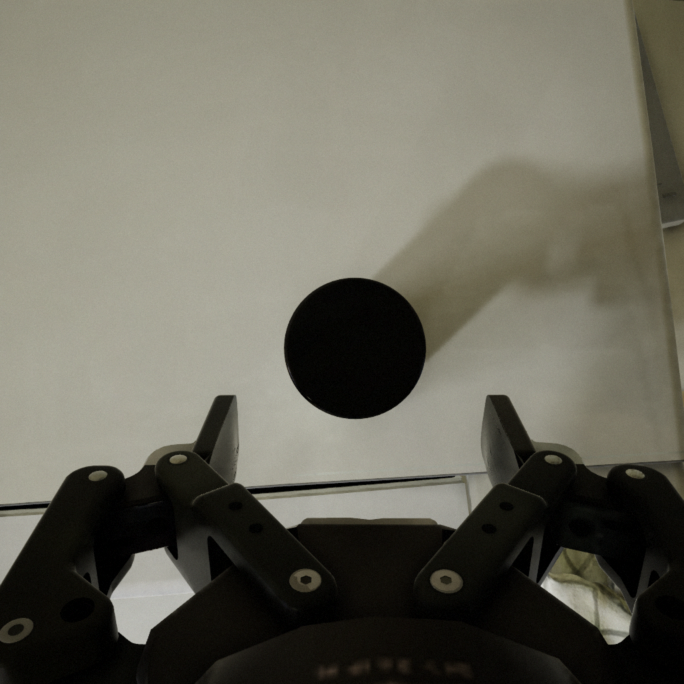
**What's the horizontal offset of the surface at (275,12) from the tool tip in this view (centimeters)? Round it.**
For the surface at (275,12): 4 centimeters left.

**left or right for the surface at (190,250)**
The answer is left.

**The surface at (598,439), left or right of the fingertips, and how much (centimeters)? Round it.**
Around 11 centimeters right.

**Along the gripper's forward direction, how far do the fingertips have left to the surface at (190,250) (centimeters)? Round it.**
Approximately 10 centimeters.

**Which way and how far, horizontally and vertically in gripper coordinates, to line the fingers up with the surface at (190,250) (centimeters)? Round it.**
Shift 7 centimeters left and 3 centimeters up.

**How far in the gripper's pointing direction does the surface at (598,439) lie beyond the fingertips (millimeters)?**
55 millimeters ahead.

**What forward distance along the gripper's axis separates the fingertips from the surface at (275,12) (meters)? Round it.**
0.15 meters more.

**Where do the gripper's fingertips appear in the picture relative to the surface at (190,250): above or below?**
In the picture, the gripper's fingertips are below the surface at (190,250).

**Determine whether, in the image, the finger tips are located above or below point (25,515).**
In the image, the finger tips are above point (25,515).

